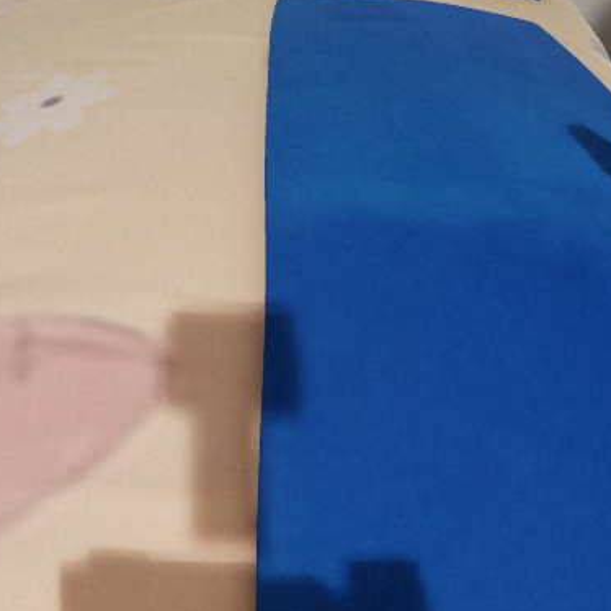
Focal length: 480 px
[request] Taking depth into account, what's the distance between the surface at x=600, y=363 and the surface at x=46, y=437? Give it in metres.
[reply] 0.207
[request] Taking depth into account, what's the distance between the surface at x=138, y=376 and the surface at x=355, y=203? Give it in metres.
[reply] 0.116
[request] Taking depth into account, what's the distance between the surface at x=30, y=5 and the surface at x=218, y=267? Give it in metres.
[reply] 0.587
